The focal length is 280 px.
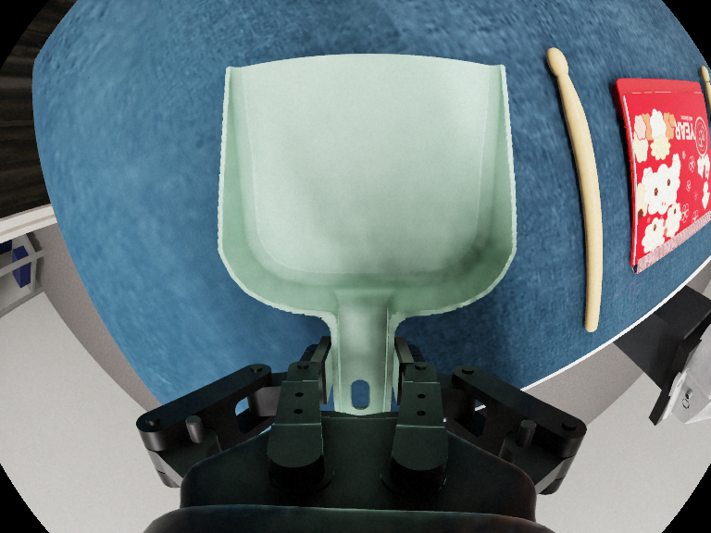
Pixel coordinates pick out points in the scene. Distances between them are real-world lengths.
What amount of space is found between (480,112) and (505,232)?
0.206 feet

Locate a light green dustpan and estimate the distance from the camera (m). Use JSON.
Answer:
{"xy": [326, 192], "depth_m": 0.136}

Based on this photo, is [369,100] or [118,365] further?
[118,365]

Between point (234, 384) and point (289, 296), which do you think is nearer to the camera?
point (234, 384)

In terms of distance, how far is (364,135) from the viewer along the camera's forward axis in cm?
12.5

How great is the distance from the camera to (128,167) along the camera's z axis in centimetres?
16.5

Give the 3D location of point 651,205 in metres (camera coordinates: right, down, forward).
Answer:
(0.268, -0.055, 0.147)

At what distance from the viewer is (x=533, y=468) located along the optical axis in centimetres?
4.9

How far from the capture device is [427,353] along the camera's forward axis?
0.209 metres

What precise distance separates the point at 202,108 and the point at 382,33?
0.427 feet

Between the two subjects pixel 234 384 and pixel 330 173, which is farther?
pixel 330 173

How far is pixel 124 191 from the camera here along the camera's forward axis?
0.171 m

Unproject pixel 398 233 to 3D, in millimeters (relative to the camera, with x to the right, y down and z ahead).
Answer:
(22, -17, 142)

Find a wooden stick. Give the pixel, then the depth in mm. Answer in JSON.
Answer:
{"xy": [591, 188], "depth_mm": 145}

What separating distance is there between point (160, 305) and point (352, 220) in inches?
7.57

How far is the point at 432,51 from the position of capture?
13.6 cm

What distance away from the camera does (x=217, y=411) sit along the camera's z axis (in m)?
0.075

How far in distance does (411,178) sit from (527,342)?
17.9 cm

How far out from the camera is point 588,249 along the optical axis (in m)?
0.167
